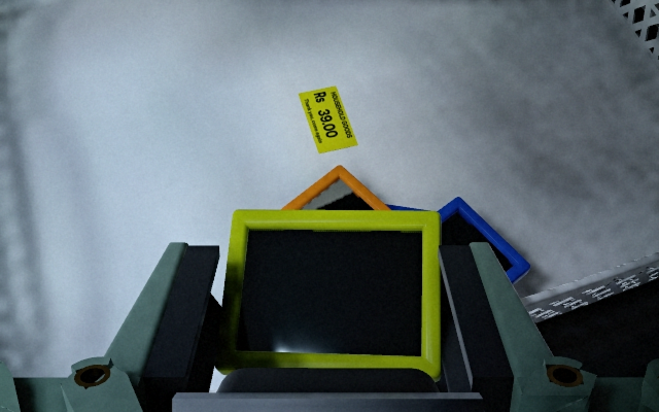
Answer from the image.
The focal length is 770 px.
Of the pair the spot at pixel (485, 305) and the spot at pixel (268, 380), the one farther out is the spot at pixel (485, 305).
The camera's distance to the spot at pixel (165, 212) comes out to 0.32 metres.
Judging by eye, the spot at pixel (258, 143) is 0.34 metres from the camera.
The actual distance between the spot at pixel (268, 380) and the spot at pixel (485, 305) is close to 0.09 metres.
As the crow flies, the spot at pixel (75, 145) to the spot at pixel (165, 212) is 0.05 metres.
Going straight from the spot at pixel (571, 196) to the spot at pixel (258, 143) covers 0.14 metres.
Along the camera's viewing axis, the spot at pixel (105, 208) is 0.32 metres out.
The estimated depth of the spot at pixel (571, 196) from the camera is 0.33 metres.
